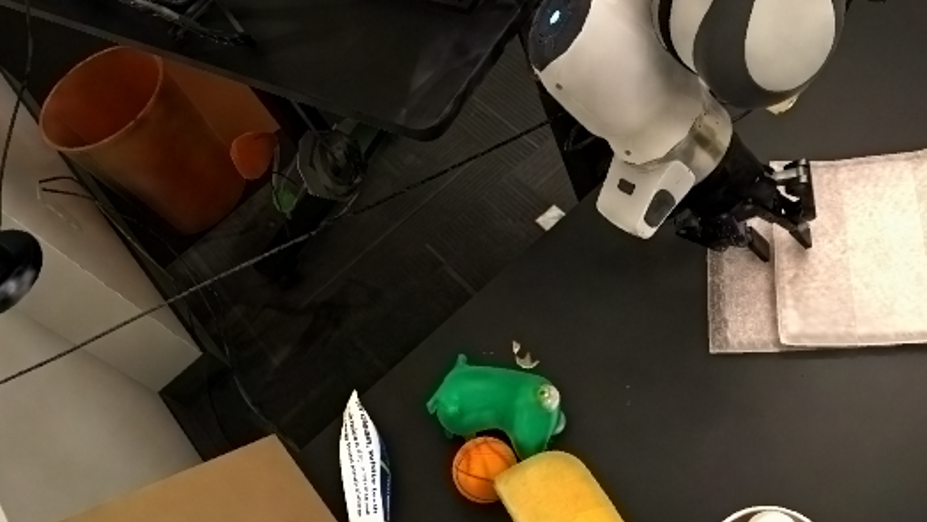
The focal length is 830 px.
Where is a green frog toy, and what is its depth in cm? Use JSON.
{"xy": [457, 399], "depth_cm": 78.0}
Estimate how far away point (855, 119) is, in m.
0.892
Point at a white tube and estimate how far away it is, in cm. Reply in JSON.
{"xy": [367, 491], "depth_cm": 79.4}
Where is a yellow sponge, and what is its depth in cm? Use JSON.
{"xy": [545, 489], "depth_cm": 69.9}
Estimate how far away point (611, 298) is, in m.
0.861
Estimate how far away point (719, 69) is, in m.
0.536
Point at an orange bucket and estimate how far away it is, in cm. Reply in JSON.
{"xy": [119, 112], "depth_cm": 204.3}
